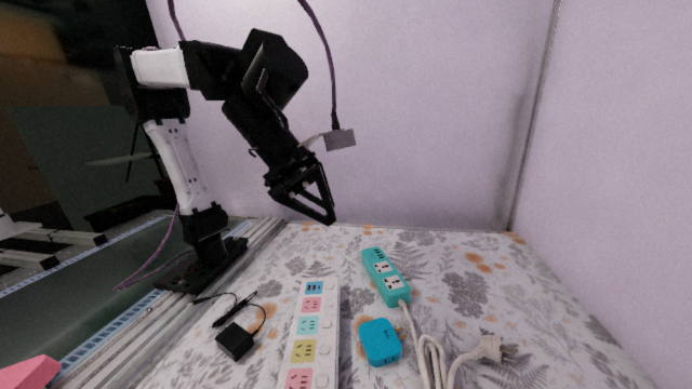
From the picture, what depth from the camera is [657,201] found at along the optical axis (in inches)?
11.58

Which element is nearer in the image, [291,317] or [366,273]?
[291,317]

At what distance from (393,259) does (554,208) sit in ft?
1.195

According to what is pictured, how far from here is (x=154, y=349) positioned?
392 mm

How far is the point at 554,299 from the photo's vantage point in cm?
42.4

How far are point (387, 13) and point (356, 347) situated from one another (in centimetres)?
71.1

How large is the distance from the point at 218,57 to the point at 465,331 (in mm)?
543

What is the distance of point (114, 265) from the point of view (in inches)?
24.21

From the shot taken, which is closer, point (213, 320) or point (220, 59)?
point (220, 59)

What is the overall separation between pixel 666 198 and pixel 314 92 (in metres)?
0.680

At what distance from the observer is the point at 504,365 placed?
32.6cm

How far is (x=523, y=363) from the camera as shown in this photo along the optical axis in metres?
0.327

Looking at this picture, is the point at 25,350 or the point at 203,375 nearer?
the point at 203,375

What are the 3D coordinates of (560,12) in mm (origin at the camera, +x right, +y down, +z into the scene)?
(451, -383, 478)

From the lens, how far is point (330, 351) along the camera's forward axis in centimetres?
33.1

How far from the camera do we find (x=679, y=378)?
26.9 cm

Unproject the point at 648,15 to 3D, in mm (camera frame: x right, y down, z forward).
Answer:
(411, -244, 309)
